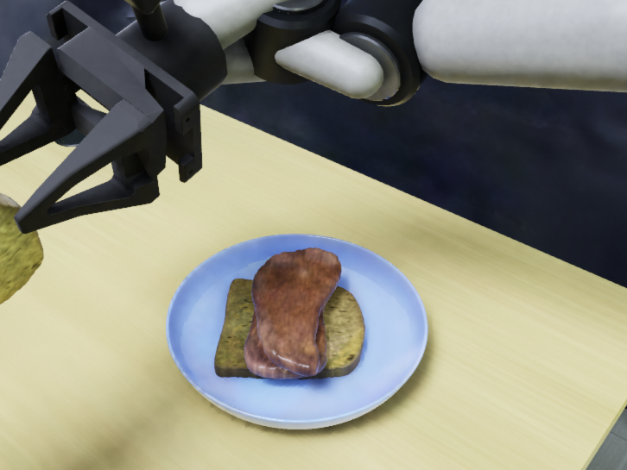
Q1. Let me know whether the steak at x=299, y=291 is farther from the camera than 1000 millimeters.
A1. nope

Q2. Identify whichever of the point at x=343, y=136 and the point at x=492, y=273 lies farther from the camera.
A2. point at x=343, y=136

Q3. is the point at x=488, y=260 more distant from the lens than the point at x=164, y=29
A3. yep

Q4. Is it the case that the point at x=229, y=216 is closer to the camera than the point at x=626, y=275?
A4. yep

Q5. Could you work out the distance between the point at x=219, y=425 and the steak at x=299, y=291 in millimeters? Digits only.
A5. 123

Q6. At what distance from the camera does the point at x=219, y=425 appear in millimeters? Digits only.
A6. 562

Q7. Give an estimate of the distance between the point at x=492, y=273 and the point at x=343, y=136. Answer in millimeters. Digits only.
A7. 833

